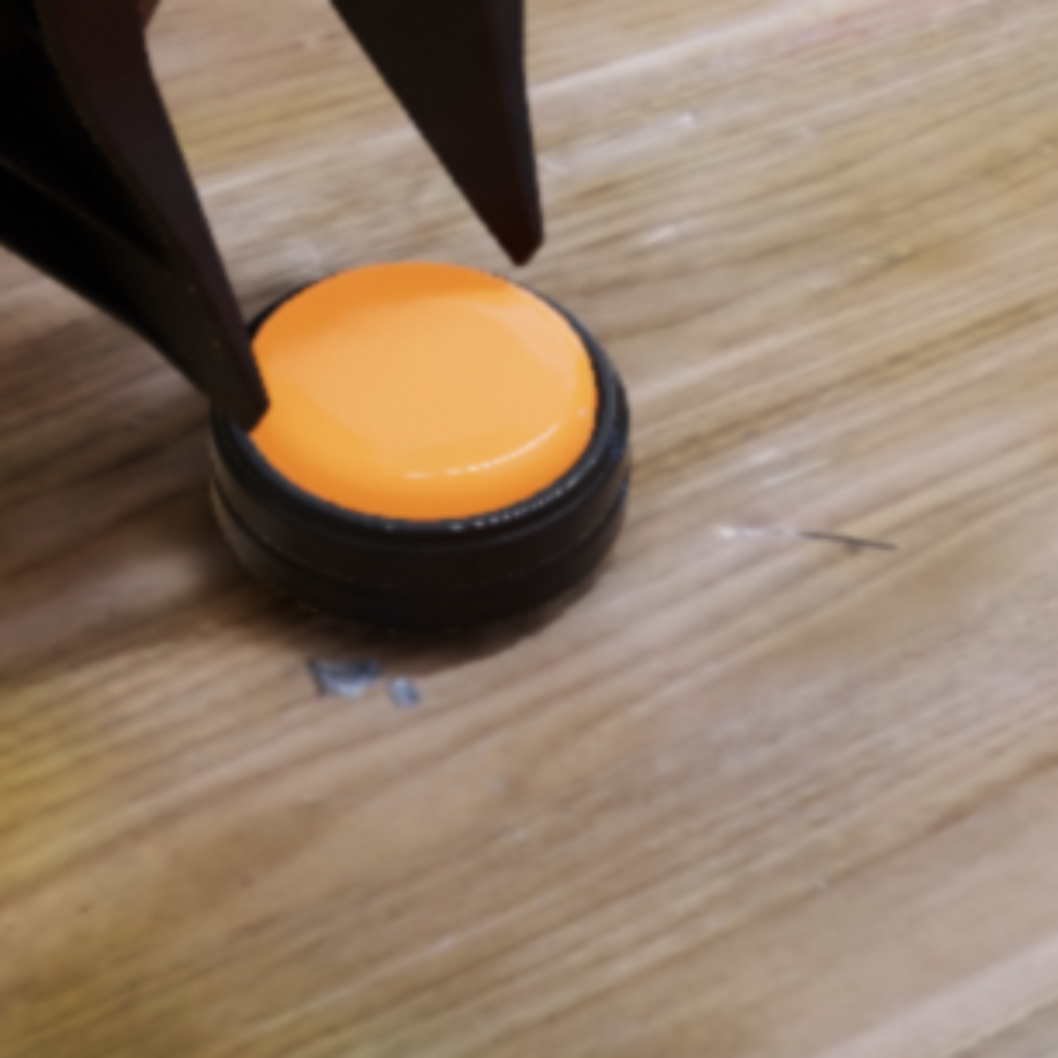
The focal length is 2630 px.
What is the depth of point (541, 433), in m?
0.542
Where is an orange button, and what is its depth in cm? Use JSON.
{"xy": [461, 399], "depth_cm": 54.3}
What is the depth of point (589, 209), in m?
0.642
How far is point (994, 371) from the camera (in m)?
0.625
